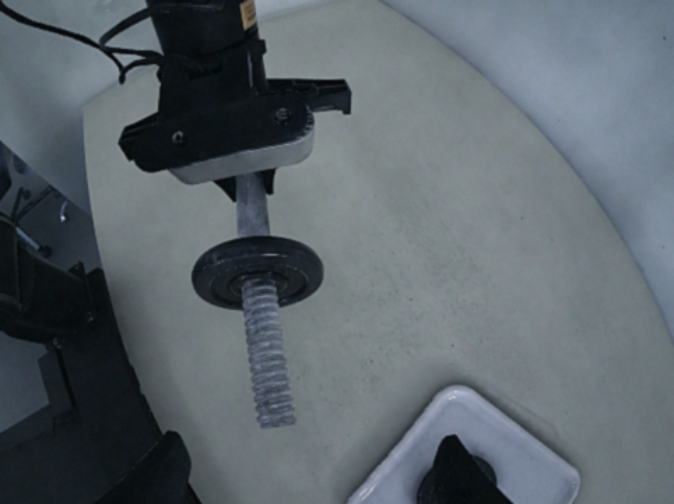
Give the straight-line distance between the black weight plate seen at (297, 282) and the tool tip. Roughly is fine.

14 cm

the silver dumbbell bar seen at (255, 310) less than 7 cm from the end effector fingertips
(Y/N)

N

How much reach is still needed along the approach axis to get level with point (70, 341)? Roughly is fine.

17 cm

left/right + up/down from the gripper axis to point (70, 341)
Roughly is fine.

left by 31 cm, then down by 9 cm

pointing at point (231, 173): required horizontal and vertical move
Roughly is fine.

left by 4 cm, then up by 9 cm

